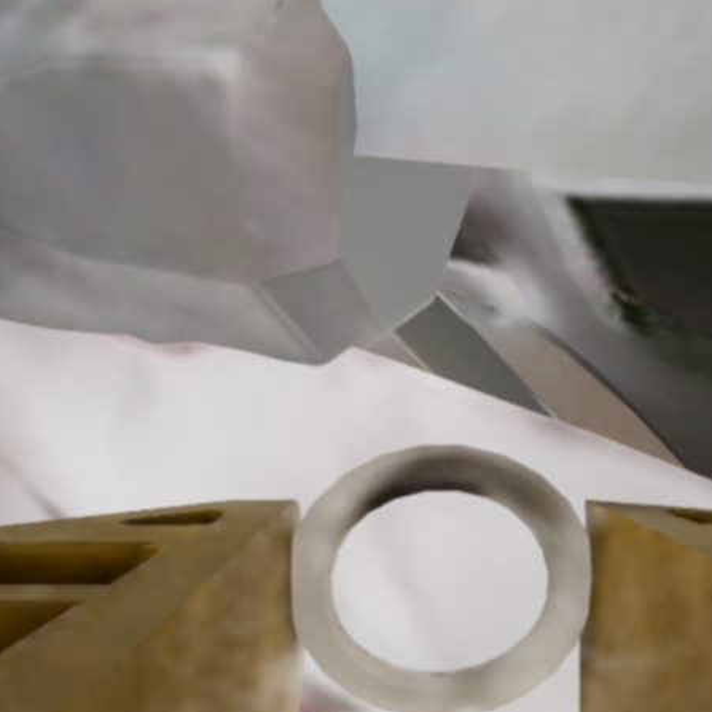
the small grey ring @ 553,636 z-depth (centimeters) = 6.5
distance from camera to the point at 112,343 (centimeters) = 8.6
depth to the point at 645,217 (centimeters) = 11.5
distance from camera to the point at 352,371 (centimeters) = 7.6
